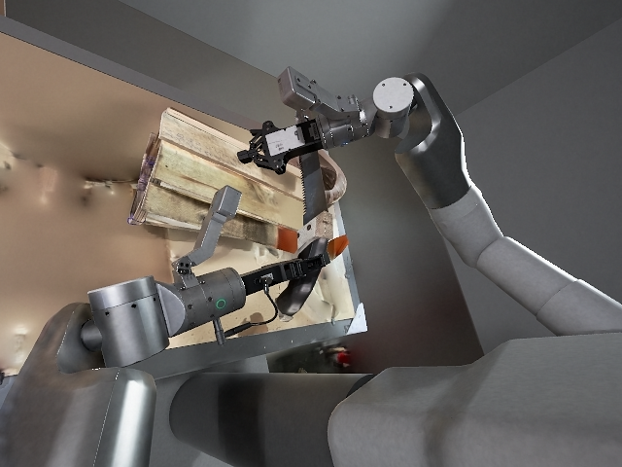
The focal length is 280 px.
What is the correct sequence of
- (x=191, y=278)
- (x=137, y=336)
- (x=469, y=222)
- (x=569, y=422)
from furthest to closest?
(x=469, y=222)
(x=191, y=278)
(x=137, y=336)
(x=569, y=422)

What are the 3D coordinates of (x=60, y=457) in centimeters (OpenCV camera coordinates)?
(-16.1, 14.4, 18.2)

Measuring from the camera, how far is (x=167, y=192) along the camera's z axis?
1.396 feet

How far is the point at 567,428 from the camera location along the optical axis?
176mm

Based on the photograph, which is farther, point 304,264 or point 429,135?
point 429,135

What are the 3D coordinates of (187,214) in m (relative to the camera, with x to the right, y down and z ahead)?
(-0.202, -0.031, 0.460)

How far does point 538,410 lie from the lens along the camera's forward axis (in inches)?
7.76

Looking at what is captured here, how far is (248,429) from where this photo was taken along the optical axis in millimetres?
469

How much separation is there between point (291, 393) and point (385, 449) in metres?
0.206

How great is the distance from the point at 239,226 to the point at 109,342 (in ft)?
0.923

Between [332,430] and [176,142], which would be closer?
[332,430]

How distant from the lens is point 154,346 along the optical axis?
279mm

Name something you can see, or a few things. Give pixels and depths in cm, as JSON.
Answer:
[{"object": "pruning saw", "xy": [313, 222], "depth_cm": 47.8}]

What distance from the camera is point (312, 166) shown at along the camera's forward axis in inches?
22.41

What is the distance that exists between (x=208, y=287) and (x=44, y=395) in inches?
6.01

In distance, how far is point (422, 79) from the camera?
42.4cm

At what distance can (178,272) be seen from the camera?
1.055 ft

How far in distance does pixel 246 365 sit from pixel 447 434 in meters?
0.793
